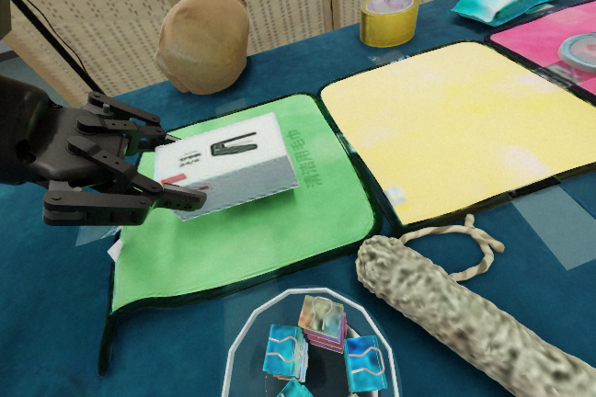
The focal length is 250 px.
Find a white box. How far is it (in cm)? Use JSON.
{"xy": [236, 148], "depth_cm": 24.2}
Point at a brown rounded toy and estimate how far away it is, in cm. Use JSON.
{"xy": [205, 38], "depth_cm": 36.4}
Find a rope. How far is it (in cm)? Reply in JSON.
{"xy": [500, 336], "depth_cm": 15.4}
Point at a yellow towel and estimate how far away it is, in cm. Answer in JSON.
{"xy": [444, 141], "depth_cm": 30.7}
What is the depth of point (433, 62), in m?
0.408
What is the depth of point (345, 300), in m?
0.158
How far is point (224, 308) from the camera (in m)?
0.235
